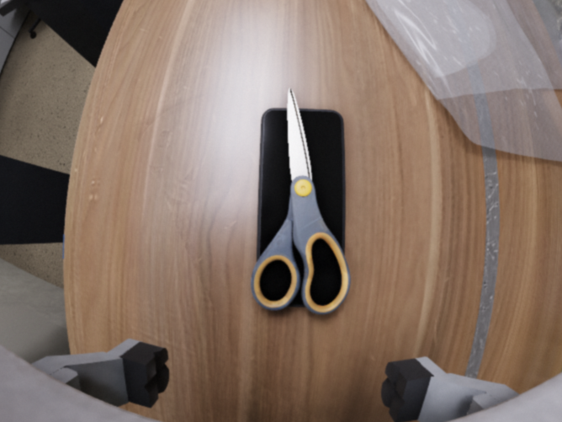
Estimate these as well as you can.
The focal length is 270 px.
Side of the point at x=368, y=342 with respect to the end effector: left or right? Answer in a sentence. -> To center on the point at x=368, y=342, the arm must translate right.
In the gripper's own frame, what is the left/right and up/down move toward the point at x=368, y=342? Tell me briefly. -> Go 8.4cm to the right and 6.1cm down.
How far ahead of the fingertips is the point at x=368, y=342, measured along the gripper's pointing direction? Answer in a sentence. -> The along-axis distance from the fingertips to the point at x=368, y=342 works out to 15.4cm.
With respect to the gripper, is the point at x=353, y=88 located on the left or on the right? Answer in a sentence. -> With respect to the fingers, the point at x=353, y=88 is located on the right.
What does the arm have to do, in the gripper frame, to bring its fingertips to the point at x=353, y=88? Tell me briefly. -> Shift 7.4cm to the right, 18.7cm up and 15.2cm forward.
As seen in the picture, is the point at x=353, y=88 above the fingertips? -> Yes.
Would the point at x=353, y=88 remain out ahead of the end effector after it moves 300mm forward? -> no
